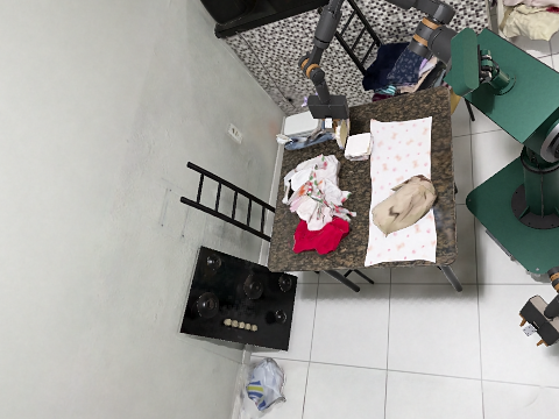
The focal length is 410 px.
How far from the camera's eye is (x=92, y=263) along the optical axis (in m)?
1.680

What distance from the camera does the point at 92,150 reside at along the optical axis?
1.722 metres

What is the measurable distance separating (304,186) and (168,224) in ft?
2.510

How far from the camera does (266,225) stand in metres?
2.744

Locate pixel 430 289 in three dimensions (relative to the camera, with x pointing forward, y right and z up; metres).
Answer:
(2.081, 0.793, -0.418)

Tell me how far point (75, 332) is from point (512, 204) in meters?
1.916

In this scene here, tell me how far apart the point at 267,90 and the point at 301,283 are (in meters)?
1.372

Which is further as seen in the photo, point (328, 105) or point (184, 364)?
point (184, 364)

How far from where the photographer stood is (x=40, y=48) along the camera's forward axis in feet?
5.174

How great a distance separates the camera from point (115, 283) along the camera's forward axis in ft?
5.776

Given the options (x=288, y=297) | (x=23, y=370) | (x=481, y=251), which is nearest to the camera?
(x=23, y=370)

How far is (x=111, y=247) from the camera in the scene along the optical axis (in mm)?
1757

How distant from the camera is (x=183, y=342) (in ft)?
6.725

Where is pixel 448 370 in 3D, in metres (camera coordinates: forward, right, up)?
(1.886, 0.809, -0.769)

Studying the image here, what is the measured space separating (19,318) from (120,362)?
0.466 m

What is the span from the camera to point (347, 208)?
1.632 m

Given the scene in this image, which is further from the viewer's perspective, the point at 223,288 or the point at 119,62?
the point at 223,288
